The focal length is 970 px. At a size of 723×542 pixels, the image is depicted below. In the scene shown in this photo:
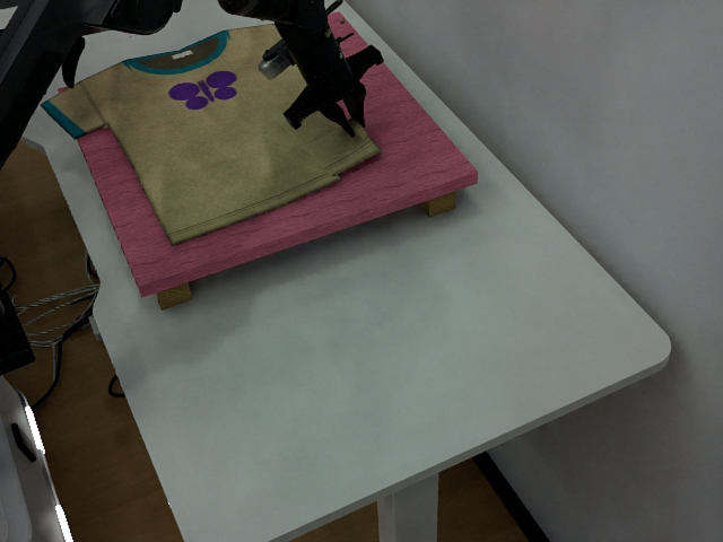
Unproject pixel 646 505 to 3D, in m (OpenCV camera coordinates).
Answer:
(0.405, 0.333, 1.377)

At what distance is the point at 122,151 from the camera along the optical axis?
1311 mm

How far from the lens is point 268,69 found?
4.061 feet

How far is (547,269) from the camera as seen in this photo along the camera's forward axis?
1.224m

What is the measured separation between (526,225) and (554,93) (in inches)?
6.95

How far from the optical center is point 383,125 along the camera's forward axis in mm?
1327

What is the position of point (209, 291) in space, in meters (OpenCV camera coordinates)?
(-0.191, 0.026, 1.221)

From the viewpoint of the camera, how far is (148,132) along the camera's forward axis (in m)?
1.331

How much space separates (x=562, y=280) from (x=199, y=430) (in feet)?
1.574

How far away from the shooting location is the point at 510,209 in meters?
1.305

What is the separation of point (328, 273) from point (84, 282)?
1.223m

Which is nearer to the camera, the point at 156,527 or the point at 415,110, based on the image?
the point at 415,110

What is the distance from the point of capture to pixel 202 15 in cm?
169.1

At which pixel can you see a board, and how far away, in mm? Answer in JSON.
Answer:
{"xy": [403, 157], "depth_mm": 1277}

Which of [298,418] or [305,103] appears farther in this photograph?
[305,103]

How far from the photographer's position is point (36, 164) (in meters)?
2.616

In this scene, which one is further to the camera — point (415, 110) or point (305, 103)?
point (415, 110)

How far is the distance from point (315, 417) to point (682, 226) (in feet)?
1.504
